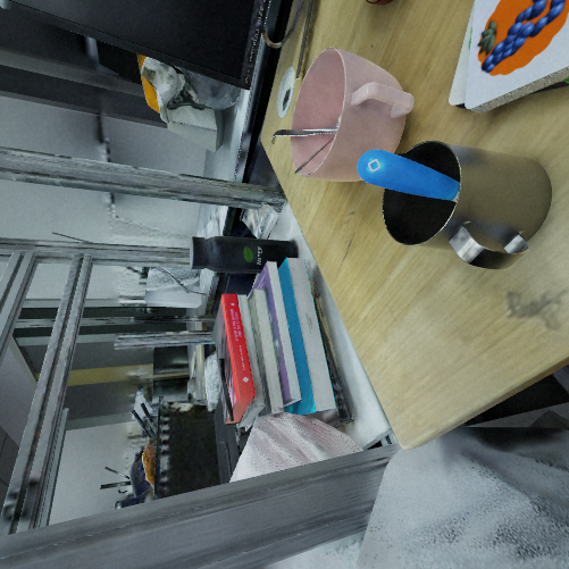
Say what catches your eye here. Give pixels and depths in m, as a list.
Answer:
- blue book (312,381): 0.498 m
- silver utensil (284,133): 0.391 m
- blue utensil (420,176): 0.216 m

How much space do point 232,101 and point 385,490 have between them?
127.6cm

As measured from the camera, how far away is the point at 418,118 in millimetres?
318

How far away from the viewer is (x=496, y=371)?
0.793ft

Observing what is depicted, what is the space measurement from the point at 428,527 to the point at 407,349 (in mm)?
179

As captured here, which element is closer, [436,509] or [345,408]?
[436,509]

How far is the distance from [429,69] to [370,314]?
0.263 meters

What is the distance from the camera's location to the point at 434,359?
296 mm

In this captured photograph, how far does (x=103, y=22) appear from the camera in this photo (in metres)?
0.556

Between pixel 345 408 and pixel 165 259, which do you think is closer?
pixel 345 408

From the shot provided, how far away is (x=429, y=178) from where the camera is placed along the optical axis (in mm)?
215

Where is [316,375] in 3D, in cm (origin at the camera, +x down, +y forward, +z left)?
(14.8, 50.5, -5.2)

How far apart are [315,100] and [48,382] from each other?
0.616 m

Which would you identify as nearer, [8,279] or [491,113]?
[491,113]

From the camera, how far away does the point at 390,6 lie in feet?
1.182

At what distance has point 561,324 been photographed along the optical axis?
0.668 ft

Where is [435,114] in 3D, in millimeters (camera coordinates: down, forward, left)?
(-164, 299, -146)

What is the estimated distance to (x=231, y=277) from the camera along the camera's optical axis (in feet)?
5.723
